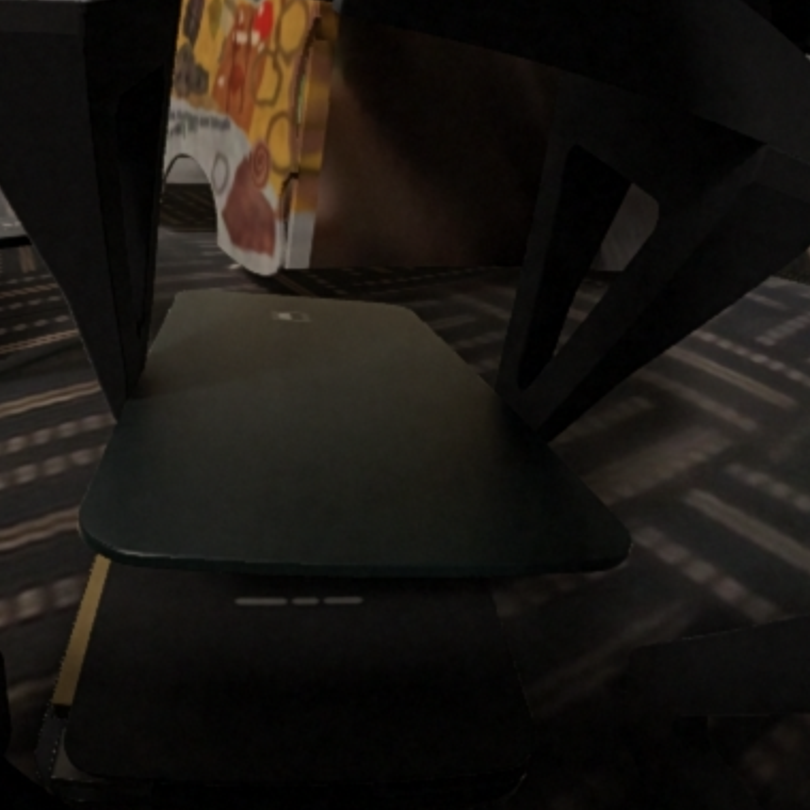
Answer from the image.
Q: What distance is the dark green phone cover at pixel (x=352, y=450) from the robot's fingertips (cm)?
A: Around 3.9 cm, I'd say.
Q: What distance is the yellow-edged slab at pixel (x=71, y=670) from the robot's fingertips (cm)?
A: Around 3.7 cm, I'd say.
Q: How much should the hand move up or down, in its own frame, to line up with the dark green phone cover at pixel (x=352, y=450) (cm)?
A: Move the gripper 3.6 cm up.
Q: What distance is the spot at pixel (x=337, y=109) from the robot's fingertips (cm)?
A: Around 19.1 cm, I'd say.
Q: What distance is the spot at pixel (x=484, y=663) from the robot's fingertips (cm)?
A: Around 2.6 cm, I'd say.
